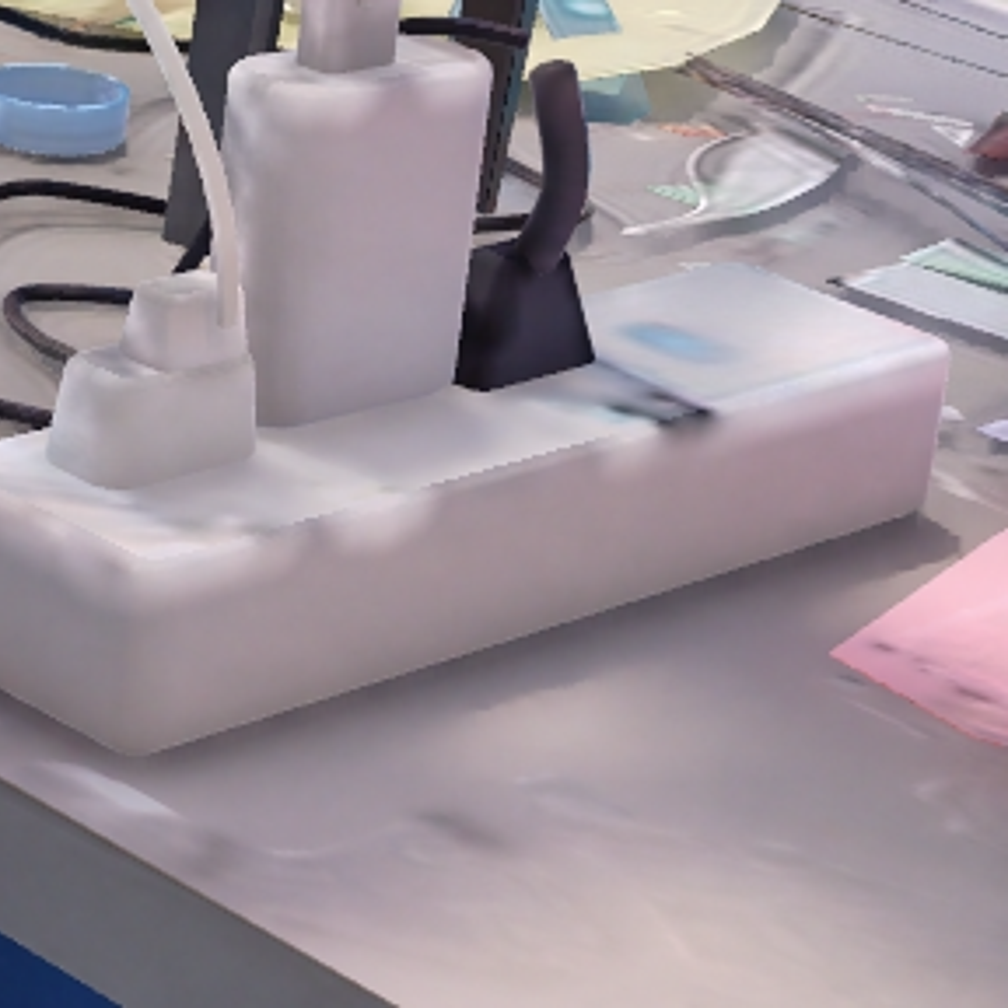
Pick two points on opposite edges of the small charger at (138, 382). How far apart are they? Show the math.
Physical size ≈ 3.1 cm
Edges: (59, 394), (251, 367)
Apparent size = √((251 − 59)² + (394 − 367)²) = 194 px
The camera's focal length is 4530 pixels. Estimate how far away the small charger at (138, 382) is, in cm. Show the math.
Distance from the camera = focal length × physical size ÷ apparent size = 4530 × 3.1 ÷ 194 = 72.4 cm
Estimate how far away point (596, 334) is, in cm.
77.6
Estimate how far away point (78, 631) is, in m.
0.675
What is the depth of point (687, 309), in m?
0.792
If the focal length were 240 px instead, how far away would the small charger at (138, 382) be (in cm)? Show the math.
Distance from the camera = focal length × physical size ÷ apparent size = 240 × 3.1 ÷ 194 = 3.8 cm
